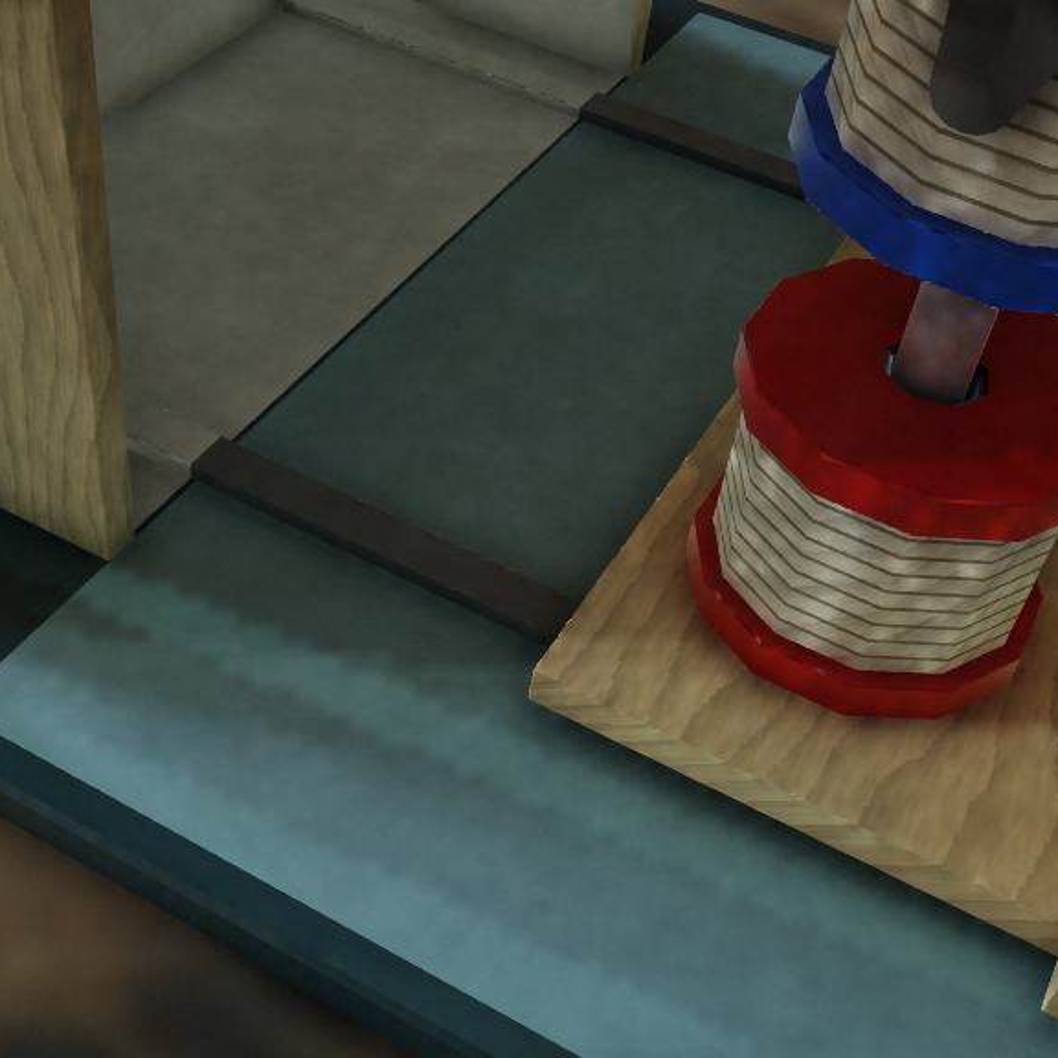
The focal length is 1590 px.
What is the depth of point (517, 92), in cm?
32.1
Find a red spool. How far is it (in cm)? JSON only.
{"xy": [873, 553], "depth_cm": 18.6}
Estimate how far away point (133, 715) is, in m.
0.202
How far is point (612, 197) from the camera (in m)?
0.299
